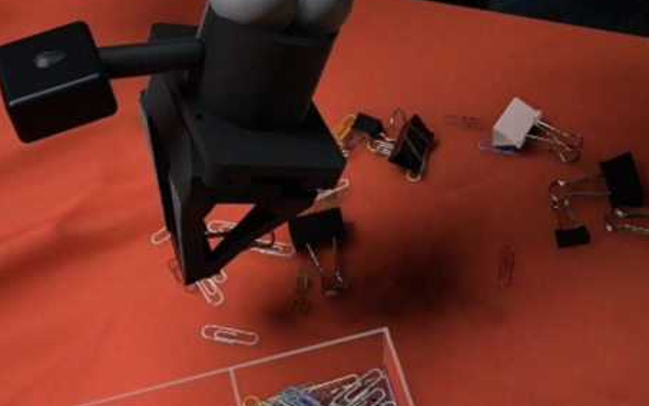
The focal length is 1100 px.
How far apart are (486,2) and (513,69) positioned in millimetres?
471

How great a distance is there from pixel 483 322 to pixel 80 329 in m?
0.22

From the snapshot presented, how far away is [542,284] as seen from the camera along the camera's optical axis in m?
0.61

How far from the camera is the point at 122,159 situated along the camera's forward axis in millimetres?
679

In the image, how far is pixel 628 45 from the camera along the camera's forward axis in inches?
28.15

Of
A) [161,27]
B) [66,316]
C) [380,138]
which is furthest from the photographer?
[380,138]

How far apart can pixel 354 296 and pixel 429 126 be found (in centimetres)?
13.2

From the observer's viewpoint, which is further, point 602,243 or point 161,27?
point 602,243

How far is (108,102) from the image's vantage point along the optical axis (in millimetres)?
443

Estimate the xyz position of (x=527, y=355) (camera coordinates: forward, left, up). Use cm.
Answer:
(58.3, -10.8, -8.1)

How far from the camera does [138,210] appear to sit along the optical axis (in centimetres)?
65.5

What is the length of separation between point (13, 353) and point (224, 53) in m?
0.24

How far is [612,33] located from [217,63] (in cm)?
35.5

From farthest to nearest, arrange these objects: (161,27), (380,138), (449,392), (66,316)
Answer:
(380,138) > (66,316) > (449,392) > (161,27)

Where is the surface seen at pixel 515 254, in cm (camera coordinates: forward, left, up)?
(62.2, -10.8, -2.9)

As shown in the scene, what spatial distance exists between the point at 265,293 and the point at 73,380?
0.12 metres

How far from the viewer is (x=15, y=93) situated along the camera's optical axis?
431 millimetres

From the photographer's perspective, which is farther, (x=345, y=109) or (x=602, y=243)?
(x=345, y=109)

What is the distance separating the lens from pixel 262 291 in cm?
61.6

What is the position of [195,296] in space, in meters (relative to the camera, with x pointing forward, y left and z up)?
(0.617, 0.073, -0.053)

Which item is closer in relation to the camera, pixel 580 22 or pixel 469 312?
pixel 469 312

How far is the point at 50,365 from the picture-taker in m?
0.59

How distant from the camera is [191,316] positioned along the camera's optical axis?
23.99 inches
